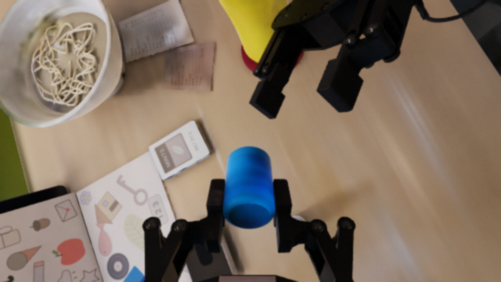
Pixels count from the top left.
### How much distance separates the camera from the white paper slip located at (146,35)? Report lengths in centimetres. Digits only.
43.3

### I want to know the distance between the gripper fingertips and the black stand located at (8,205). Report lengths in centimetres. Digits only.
44.2

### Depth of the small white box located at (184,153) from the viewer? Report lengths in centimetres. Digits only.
38.7

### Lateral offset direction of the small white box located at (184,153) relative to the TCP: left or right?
left

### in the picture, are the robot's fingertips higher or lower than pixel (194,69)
lower

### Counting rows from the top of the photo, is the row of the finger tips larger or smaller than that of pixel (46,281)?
smaller

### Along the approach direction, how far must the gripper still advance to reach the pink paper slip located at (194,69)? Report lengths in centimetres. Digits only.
29.3

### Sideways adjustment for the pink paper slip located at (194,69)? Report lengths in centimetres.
left 8.5

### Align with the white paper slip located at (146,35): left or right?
left

